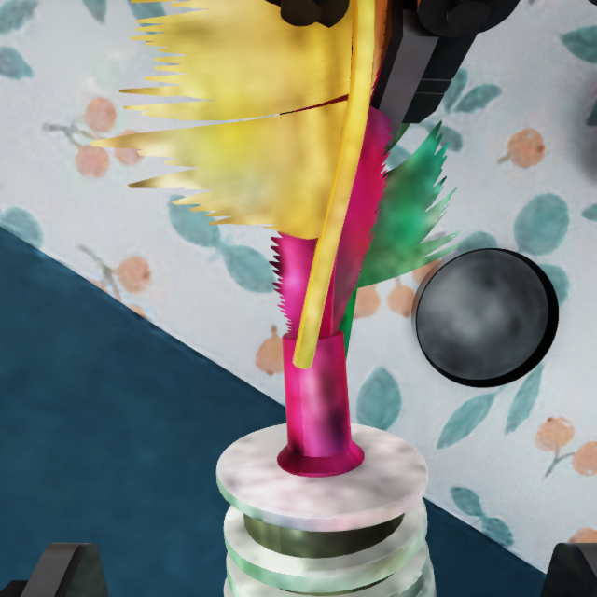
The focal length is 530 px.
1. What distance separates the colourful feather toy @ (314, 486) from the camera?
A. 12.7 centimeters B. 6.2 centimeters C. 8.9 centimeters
C
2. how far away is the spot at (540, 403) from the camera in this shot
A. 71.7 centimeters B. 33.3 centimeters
B
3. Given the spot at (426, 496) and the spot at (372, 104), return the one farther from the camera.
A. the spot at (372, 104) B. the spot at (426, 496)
B
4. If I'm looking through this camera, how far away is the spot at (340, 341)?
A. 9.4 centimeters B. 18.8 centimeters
A
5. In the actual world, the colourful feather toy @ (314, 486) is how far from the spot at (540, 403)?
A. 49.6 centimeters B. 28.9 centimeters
B
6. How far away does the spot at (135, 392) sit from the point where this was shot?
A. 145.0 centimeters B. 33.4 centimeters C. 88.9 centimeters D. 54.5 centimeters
B
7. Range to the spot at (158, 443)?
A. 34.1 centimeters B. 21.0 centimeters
A
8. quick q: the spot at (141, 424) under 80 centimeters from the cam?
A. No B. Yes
B
